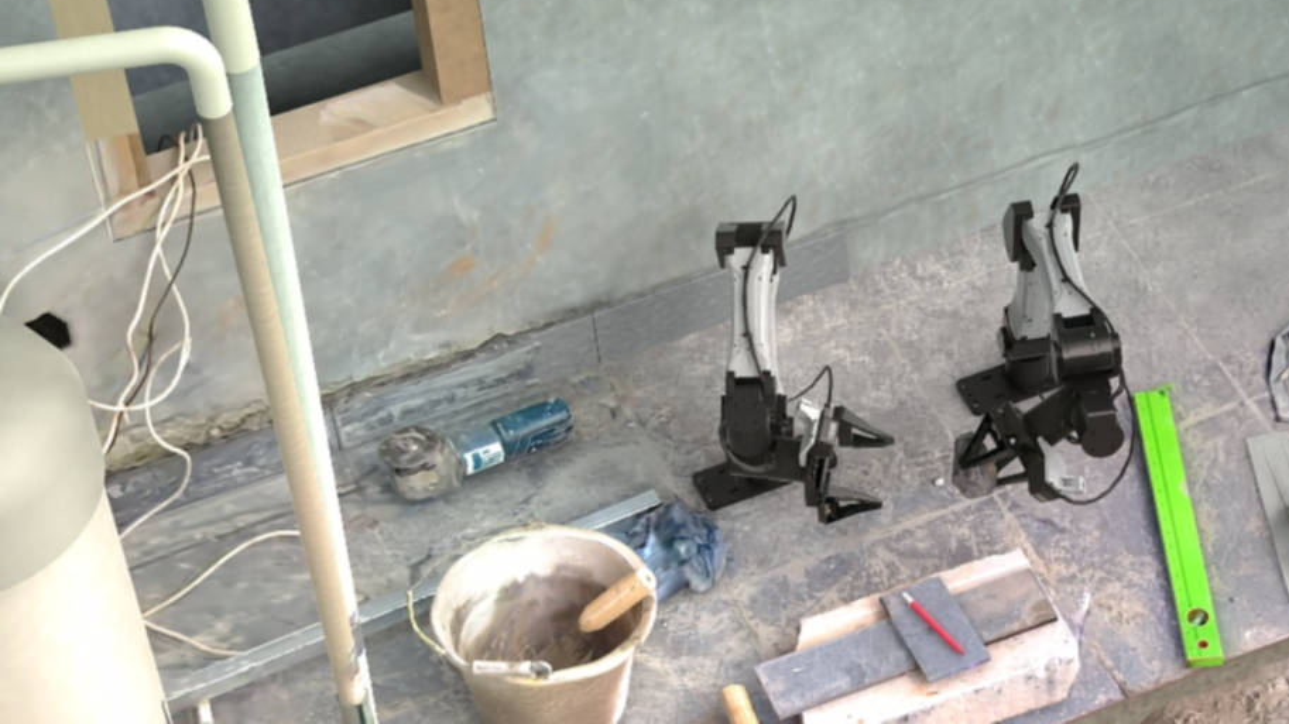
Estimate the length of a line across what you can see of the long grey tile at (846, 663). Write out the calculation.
Actual size ≈ 19.7 cm
Edges: (765, 693), (904, 643)
Size in pixels = √((904 - 765)² + (693 - 643)²) = 148 px
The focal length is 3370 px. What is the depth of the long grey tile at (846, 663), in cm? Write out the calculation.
Depth = focal length · actual size / size in pixels = 3370 · 19.7 / 148 = 448.6 cm
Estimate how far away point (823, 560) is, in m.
4.633
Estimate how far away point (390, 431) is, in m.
4.843
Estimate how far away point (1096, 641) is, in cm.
450.4
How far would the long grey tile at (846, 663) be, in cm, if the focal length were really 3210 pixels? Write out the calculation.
Depth = focal length · actual size / size in pixels = 3210 · 19.7 / 148 = 427.3 cm
